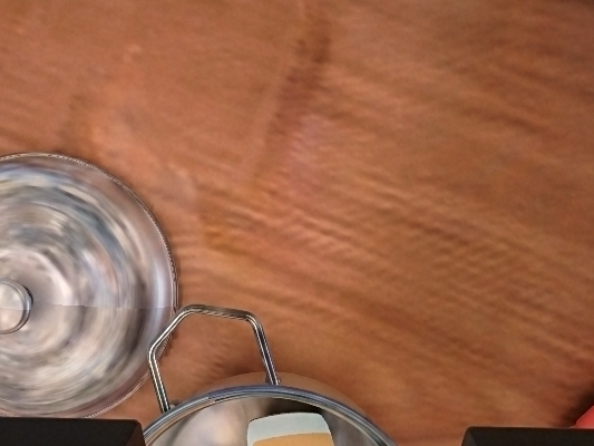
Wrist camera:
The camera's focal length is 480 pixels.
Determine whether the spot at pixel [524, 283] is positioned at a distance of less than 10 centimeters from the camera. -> No.
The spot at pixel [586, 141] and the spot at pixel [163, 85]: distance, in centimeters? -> 14 centimeters.
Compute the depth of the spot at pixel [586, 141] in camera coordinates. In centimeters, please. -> 16 centimeters.
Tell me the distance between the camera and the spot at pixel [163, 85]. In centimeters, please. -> 16 centimeters.
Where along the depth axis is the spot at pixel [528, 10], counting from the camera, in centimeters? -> 15 centimeters.
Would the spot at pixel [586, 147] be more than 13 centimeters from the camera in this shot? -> Yes.
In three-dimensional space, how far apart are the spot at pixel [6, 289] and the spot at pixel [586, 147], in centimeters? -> 19 centimeters.
